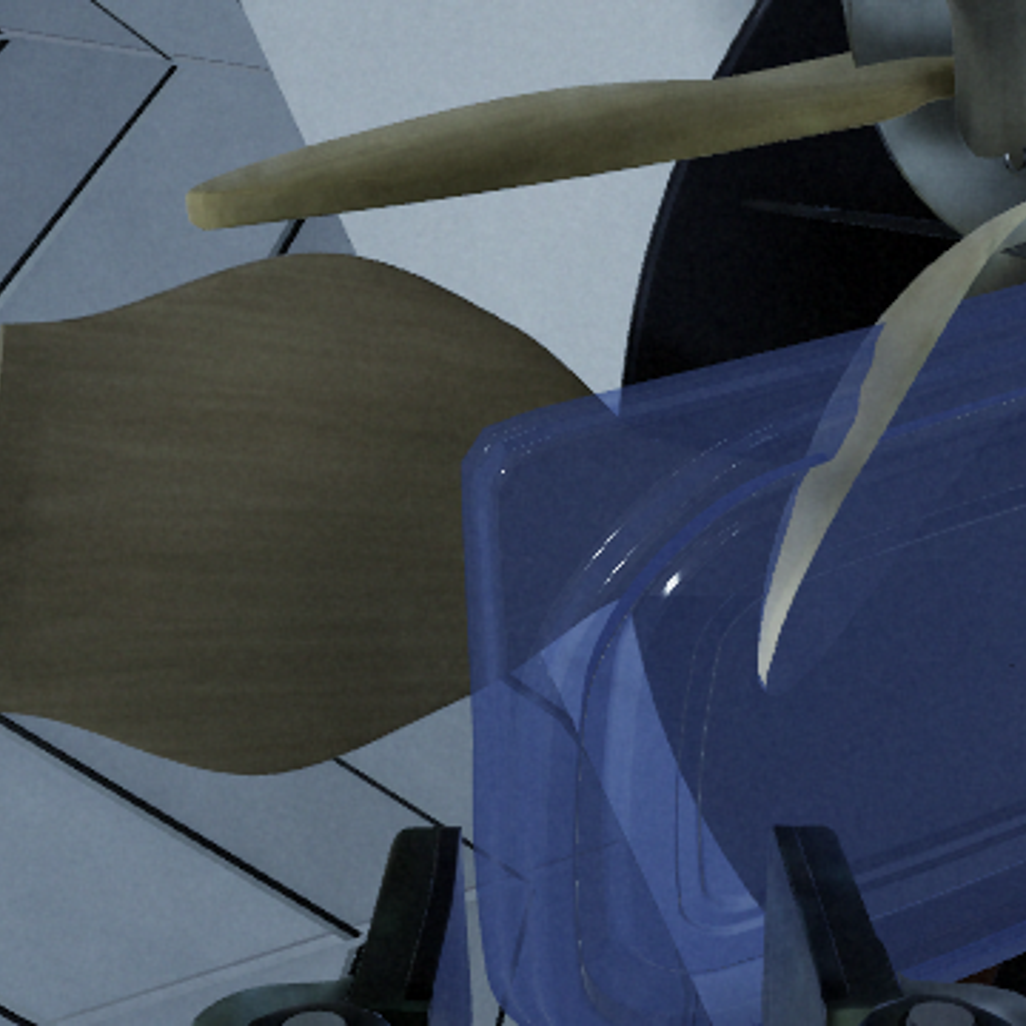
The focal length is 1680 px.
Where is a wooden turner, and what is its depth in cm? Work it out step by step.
Location: (237, 511)
Edge pixels: (248, 774), (306, 254)
Apparent size = sqrt((306 - 248)^2 + (774 - 254)^2) = 523 px
Physical size ≈ 6.5 cm
Distance = focal length * physical size / apparent size = 1680 * 6.5 / 523 = 20.9 cm
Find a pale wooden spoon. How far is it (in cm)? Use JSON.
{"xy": [582, 138], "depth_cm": 14.7}
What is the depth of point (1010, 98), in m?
0.202
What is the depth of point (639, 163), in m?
0.150
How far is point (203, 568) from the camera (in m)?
0.203
